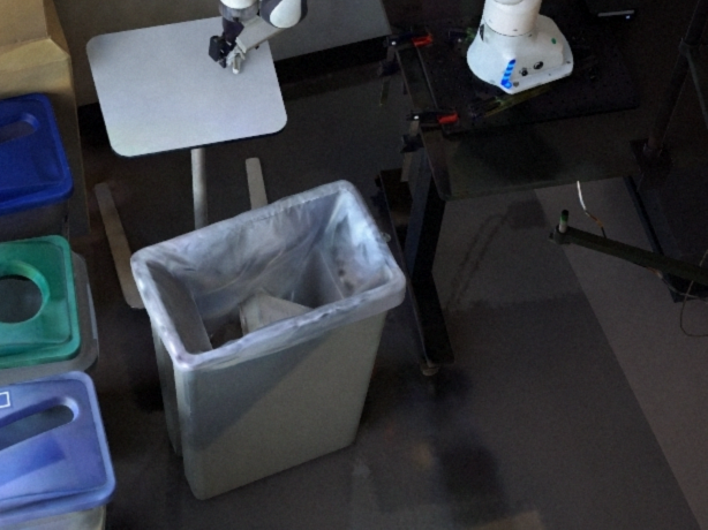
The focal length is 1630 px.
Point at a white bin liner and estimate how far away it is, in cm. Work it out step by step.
Pixel: (287, 243)
Edges: (151, 320), (388, 235)
Size in pixels = √((388 − 151)² + (320 − 235)²) = 252 px
Physical size ≈ 51.3 cm
Depth = focal length × physical size / size in pixels = 1630 × 51.3 / 252 = 331.8 cm
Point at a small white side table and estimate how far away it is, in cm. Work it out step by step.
Pixel: (172, 88)
Edges: (109, 142), (282, 98)
Size in pixels = √((282 − 109)² + (142 − 98)²) = 179 px
Physical size ≈ 40.2 cm
Depth = focal length × physical size / size in pixels = 1630 × 40.2 / 179 = 366.1 cm
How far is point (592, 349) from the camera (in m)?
4.041
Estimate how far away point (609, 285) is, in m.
4.147
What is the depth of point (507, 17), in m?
3.266
